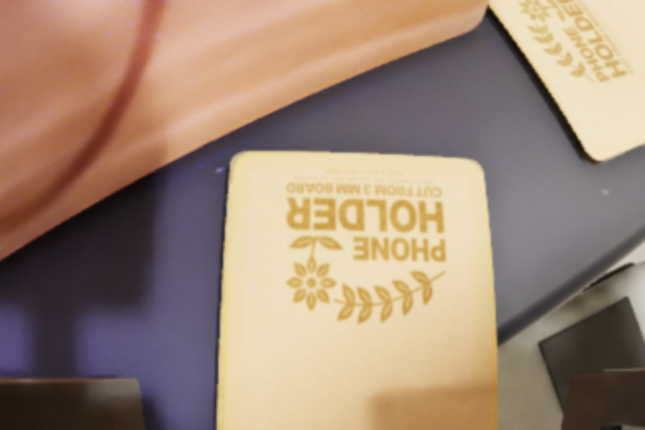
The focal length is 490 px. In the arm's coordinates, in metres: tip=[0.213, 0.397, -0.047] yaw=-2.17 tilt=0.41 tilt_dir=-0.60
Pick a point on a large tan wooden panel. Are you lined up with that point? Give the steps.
Large tan wooden panel: at (644, 82)
Going straight down, the gripper lands at: (354, 409)
Offset right in the image ≈ 0.107 m
Offset up in the image ≈ 0.101 m
Image right, in the arm's axes = (cos(yaw), sin(yaw)) = (cos(-2.17), sin(-2.17)) = (-0.564, -0.826)
Image up, in the arm's axes = (-sin(yaw), cos(yaw)) = (0.826, -0.564)
Move = offset right × image right + offset up × image up = 0.107 × (-0.564, -0.826) + 0.101 × (0.826, -0.564) = (0.023, -0.145) m
Target = tip + move = (0.213, 0.397) + (0.023, -0.145) = (0.236, 0.252) m
Distance to move = √(0.023² + (-0.145)²) = 0.147 m
Lined up (within 0.02 m)? 0.147 ≥ 0.02, so no
